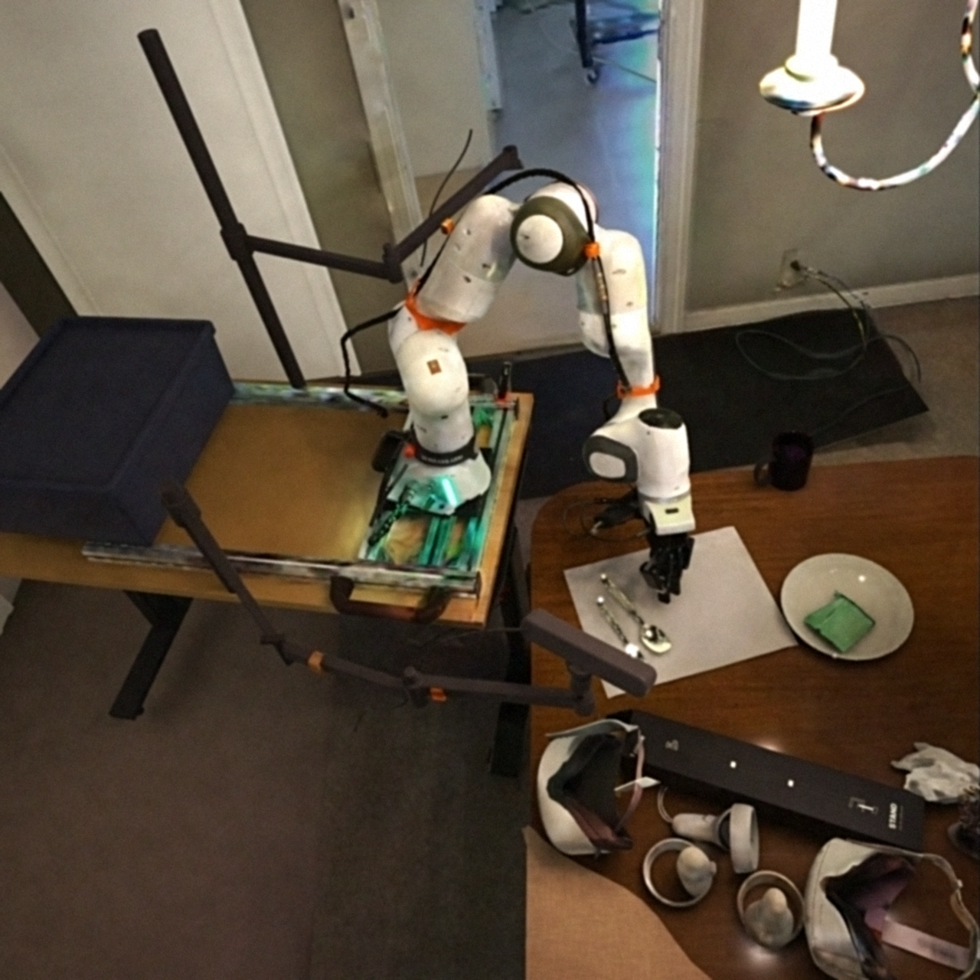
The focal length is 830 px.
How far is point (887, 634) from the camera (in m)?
1.443
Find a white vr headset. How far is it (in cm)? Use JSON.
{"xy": [563, 777], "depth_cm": 126.4}
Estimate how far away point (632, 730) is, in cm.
133.2
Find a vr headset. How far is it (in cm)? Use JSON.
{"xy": [846, 919], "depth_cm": 110.7}
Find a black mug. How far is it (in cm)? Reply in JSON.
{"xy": [795, 467], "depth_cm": 162.1}
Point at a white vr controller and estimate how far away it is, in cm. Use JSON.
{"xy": [744, 840], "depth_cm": 118.3}
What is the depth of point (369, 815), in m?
2.168
